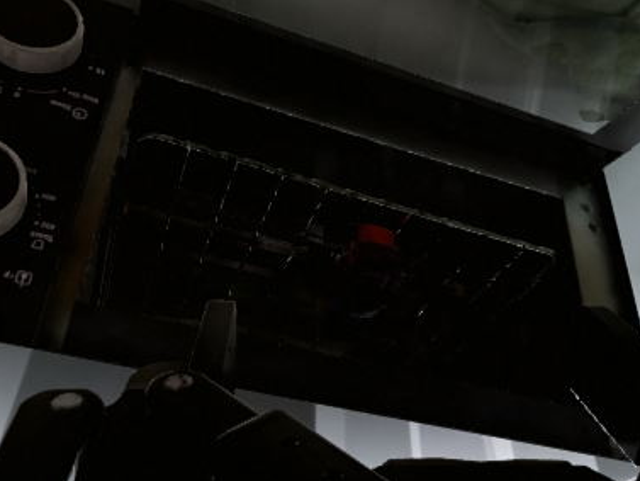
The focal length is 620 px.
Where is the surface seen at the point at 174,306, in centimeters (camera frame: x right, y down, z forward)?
(-11.5, 5.3, 47.6)

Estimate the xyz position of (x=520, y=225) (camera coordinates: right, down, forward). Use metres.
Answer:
(0.129, -0.008, 0.407)

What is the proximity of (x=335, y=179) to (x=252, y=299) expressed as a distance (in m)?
0.145

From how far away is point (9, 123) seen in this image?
0.836 feet

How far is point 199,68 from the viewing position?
323 mm

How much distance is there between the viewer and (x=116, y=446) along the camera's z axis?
98 millimetres

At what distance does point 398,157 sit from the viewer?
38.1 cm

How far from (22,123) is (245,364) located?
0.451 ft

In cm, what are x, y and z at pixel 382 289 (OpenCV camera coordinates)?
(3.2, 2.7, 32.4)

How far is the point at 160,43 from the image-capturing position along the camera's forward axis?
0.322 meters

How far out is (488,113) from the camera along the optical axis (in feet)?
1.142

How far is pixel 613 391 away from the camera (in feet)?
0.453

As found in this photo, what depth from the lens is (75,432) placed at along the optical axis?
9.3cm

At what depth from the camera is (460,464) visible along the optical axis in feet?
0.312
